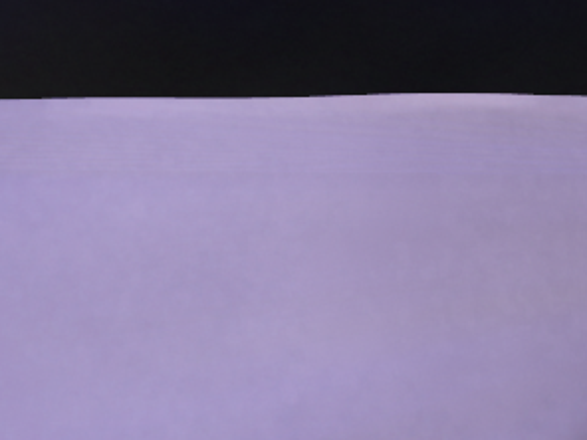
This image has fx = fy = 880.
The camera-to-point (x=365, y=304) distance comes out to 9 inches.
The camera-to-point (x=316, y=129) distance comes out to 10 inches.
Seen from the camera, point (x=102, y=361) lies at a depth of 9 inches.
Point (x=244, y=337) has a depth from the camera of 9 inches.
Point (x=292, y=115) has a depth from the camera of 10 inches.
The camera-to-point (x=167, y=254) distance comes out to 9 inches.
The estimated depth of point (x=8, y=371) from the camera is 9 inches.
